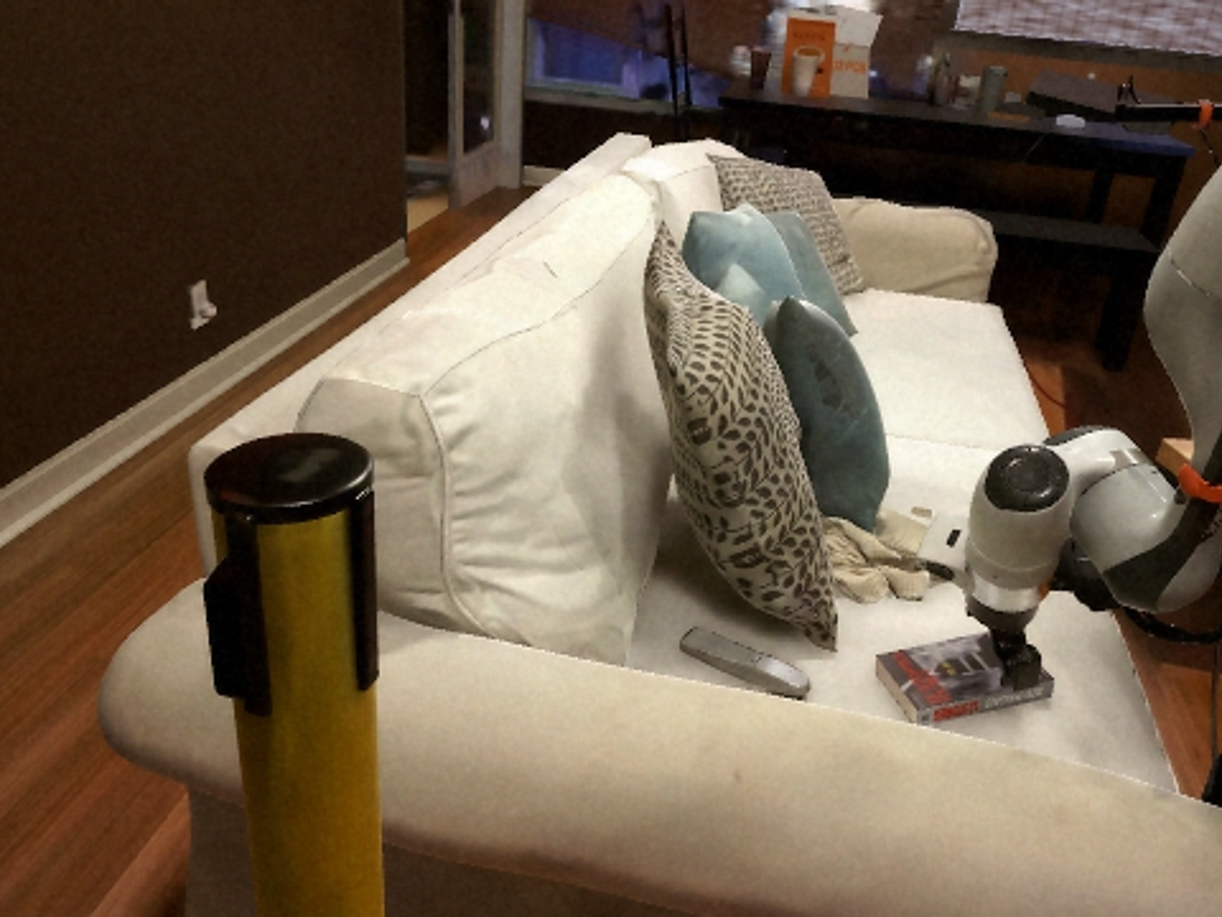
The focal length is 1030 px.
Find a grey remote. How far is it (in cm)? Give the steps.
Pixel: (739, 658)
Endpoints: (682, 637), (810, 690)
Size in the image = sqrt((810 - 682)^2 + (690 - 637)^2) = 139 px
Physical size: about 16.7 cm
Depth = focal length * physical size / size in the image = 1030 * 16.7 / 139 = 123.7 cm
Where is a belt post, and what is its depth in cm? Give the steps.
Pixel: (319, 584)
Endpoints: (214, 677), (378, 674)
Size in the image = sqrt((378 - 214)^2 + (677 - 674)^2) = 164 px
Physical size: about 7.0 cm
Depth = focal length * physical size / size in the image = 1030 * 7.0 / 164 = 44.0 cm
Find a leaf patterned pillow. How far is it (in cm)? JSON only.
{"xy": [754, 457], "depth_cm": 114.0}
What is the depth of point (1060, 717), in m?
1.16
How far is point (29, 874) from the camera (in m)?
1.44
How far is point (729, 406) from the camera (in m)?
1.11
